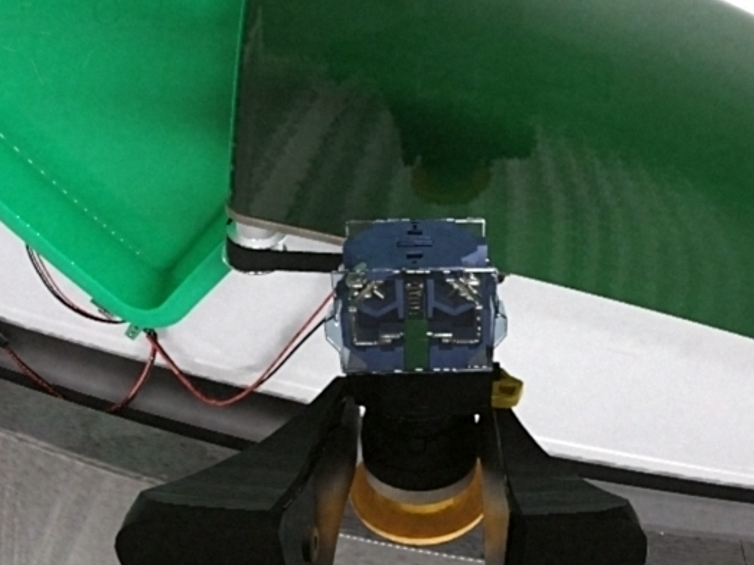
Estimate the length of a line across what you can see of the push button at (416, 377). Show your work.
Physical size ≈ 3.3 cm
Edges: (347, 388), (499, 365)
Size in the image = √((499 - 347)² + (388 - 365)²) = 154 px
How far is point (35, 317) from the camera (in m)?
0.34
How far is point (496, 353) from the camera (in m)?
0.33
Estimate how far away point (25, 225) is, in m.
0.25
